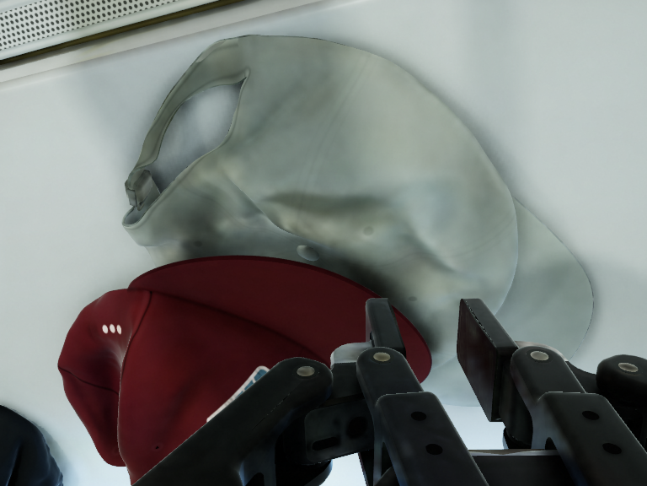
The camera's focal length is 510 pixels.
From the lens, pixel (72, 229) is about 0.331 meters away.
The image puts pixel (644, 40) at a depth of 0.223 meters.
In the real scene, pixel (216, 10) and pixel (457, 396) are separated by 0.354 meters, point to point.
